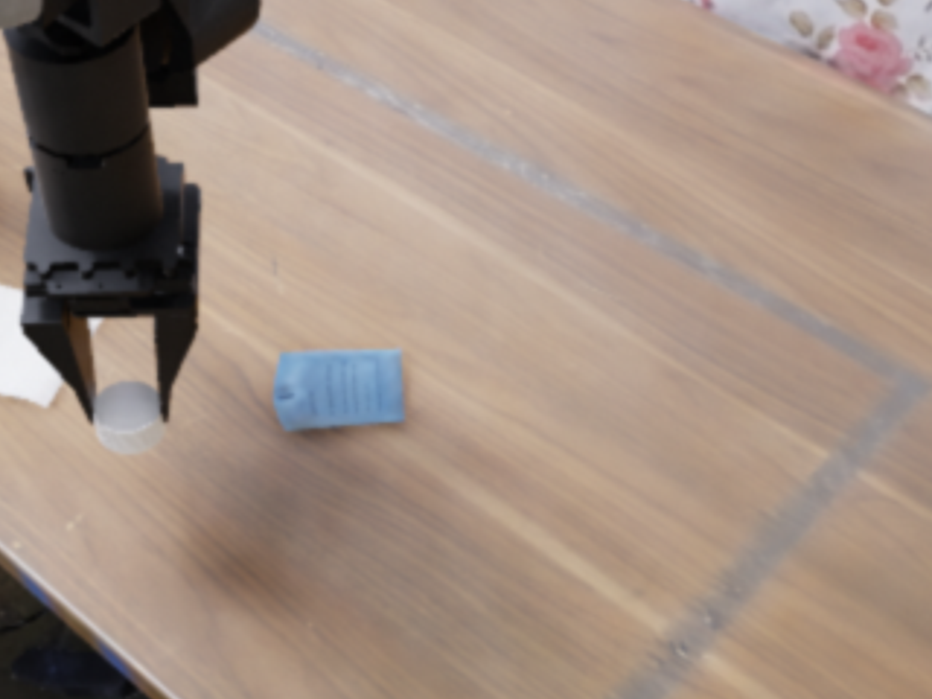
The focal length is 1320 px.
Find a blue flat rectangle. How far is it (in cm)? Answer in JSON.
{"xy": [327, 377], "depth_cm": 84.3}
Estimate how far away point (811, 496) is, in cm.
79.5
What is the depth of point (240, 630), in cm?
73.7
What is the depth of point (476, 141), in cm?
98.8
